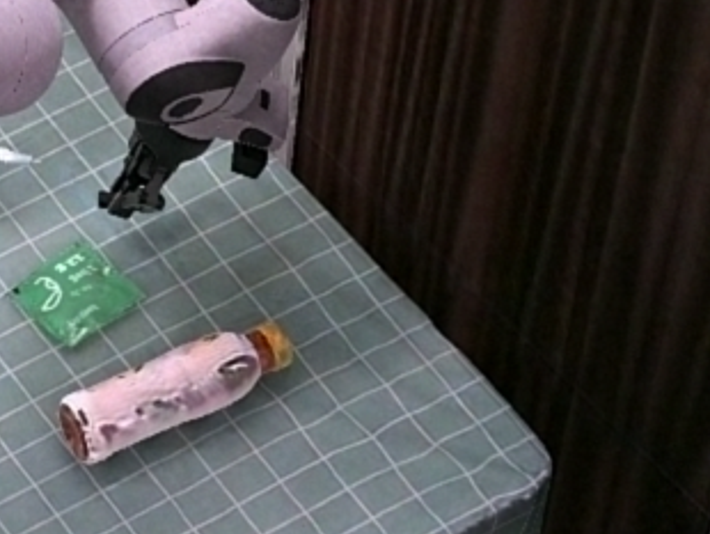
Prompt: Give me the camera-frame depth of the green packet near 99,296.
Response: 362 cm

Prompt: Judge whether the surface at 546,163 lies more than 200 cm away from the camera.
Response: yes

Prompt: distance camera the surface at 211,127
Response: 346 cm

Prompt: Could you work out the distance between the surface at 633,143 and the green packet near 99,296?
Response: 52 cm

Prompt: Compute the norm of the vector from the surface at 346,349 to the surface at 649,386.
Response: 42 cm

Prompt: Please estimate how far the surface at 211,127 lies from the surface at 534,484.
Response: 44 cm

